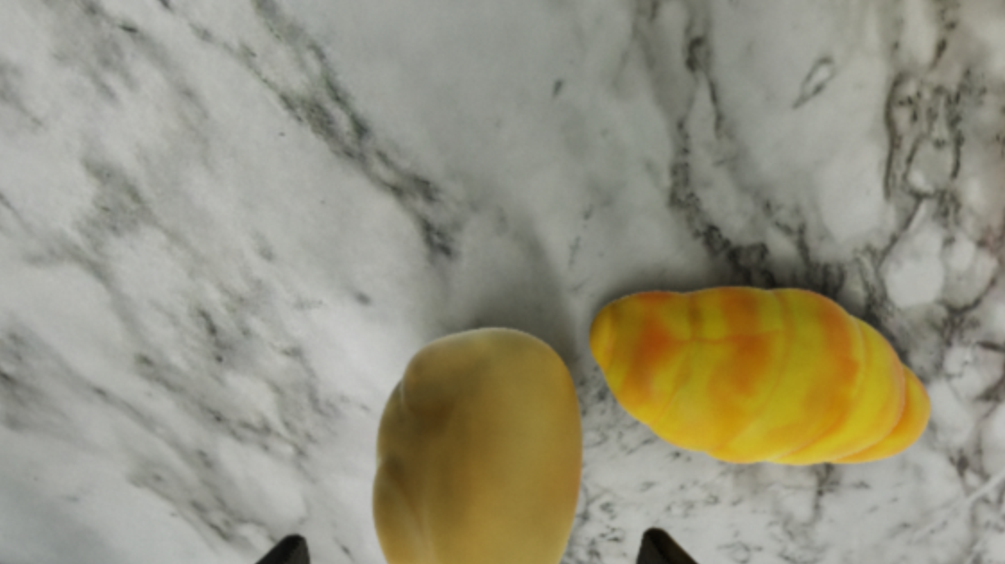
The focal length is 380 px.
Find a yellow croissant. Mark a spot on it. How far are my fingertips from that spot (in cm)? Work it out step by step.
Where the fingertips would meet: at (477, 548), depth ≈ 9.2 cm
Yellow croissant: at (789, 407), depth ≈ 11.9 cm
Ahead = object depth - fingertip depth = 11.9 - 9.2 = 2.7 cm
Right of the fingertips ≈ 9.5 cm
Down from the fingertips ≈ -2.8 cm
Straight-line distance = sqrt(ahead^2 + right^2 + down^2) = sqrt(2.7^2 + 9.5^2 + (-2.8)^2) = 10.3 cm
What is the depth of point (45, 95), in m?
0.118
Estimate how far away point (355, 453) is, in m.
0.152
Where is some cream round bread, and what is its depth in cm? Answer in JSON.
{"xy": [472, 412], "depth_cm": 8.6}
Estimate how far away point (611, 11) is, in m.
0.118
